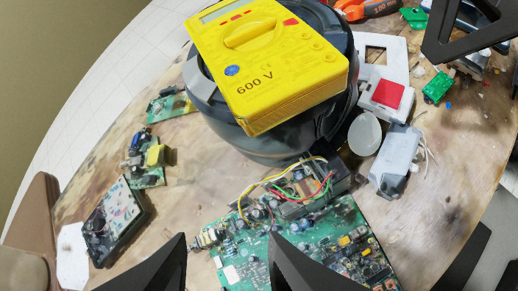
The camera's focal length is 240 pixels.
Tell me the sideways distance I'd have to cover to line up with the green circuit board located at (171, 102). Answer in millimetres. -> left: 87 millimetres
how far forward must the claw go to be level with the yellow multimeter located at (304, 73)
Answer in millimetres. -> 44 millimetres
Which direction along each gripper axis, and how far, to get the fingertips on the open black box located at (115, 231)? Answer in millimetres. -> left: 150 millimetres, down: 118 millimetres, forward: 149 millimetres
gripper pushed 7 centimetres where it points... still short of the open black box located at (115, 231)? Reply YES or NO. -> YES
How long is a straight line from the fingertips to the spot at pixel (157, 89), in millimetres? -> 367 millimetres
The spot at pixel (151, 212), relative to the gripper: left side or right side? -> left
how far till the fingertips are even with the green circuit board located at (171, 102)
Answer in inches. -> 11.4 inches
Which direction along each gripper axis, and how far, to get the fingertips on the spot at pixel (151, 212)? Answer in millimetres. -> left: 101 millimetres, down: 100 millimetres, forward: 171 millimetres
